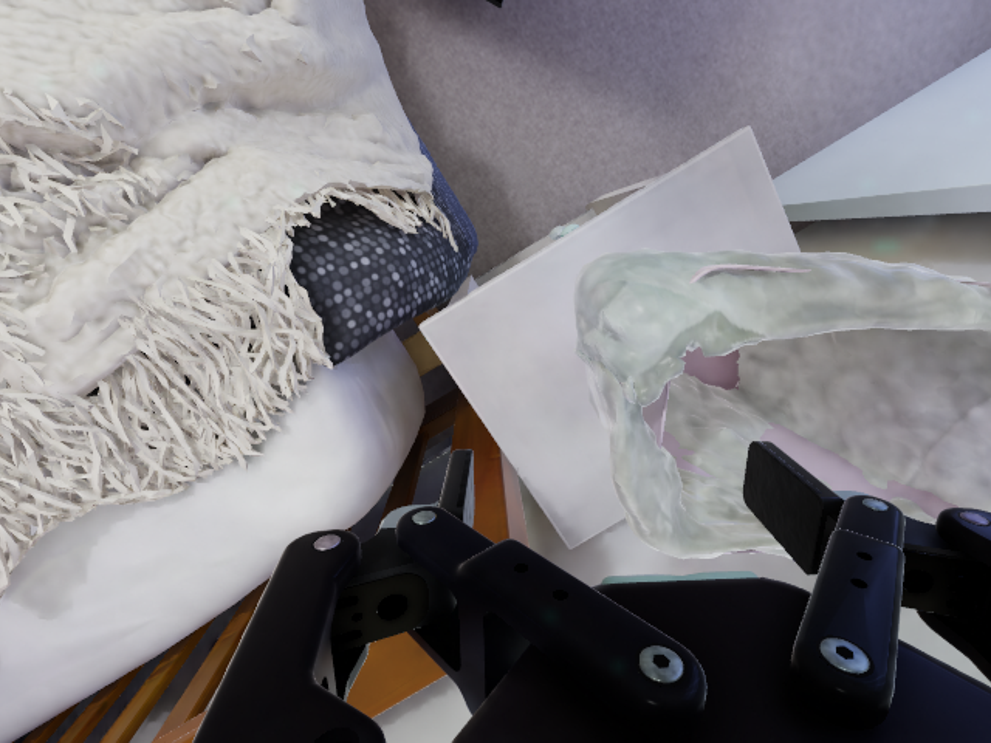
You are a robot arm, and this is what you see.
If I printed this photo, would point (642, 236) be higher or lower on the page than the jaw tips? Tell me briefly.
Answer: In the photo, point (642, 236) appears higher than the jaw tips.
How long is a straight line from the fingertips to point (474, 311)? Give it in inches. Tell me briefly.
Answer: Roughly 14.4 in.
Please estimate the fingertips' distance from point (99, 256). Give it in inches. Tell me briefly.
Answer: 16.5 in.
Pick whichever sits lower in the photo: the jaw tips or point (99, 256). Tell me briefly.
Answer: The jaw tips are lower in the photo.
